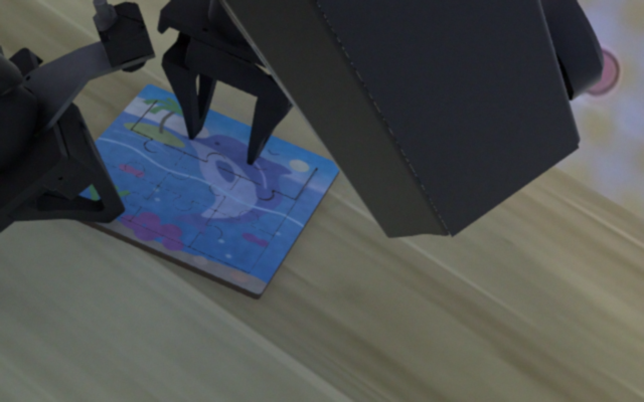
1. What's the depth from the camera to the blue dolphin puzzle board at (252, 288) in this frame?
Maybe 83.3 cm.
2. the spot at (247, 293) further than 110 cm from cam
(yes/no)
no
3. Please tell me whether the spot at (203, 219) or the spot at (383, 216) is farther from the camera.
The spot at (203, 219), by depth.
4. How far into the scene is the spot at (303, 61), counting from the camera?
Roughly 42.5 cm from the viewpoint.
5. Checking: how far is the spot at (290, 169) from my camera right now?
92.5 cm or so.
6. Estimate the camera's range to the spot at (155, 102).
Depth: 94.8 cm.
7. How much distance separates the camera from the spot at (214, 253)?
The depth is 84.8 cm.
